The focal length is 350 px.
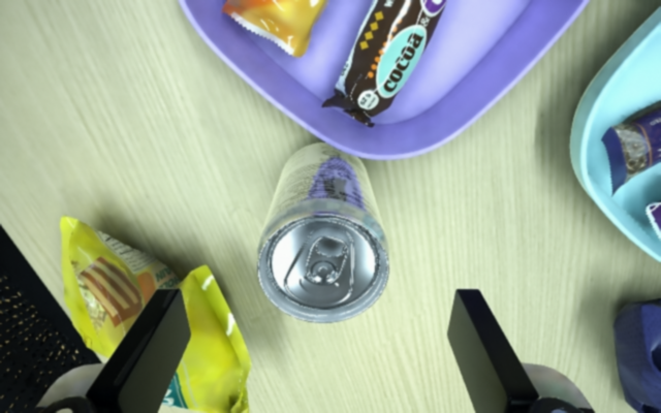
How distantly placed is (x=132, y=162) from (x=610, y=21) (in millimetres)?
300

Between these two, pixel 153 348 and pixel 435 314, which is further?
pixel 435 314

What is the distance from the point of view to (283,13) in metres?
0.174

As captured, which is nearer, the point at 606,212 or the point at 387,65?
the point at 387,65

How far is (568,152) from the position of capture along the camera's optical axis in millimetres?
232

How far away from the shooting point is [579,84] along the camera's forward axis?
0.702ft

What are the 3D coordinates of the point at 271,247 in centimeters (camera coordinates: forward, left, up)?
(14.5, 2.4, -1.7)

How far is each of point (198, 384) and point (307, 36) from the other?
0.225 meters

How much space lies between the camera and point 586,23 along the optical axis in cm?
20.0

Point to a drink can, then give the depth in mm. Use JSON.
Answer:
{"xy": [328, 201], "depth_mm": 140}

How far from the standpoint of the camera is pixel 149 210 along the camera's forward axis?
0.247 metres

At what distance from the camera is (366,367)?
314mm

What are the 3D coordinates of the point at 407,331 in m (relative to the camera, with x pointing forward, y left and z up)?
(0.297, -0.065, -0.106)

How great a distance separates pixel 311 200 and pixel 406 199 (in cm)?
12.1

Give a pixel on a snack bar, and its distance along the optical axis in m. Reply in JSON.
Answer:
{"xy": [380, 43], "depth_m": 0.175}

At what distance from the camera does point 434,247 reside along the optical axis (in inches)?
10.32

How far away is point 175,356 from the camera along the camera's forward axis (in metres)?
0.106

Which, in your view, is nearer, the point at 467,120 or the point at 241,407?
the point at 467,120

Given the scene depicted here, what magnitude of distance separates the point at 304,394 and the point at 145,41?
1.013 feet
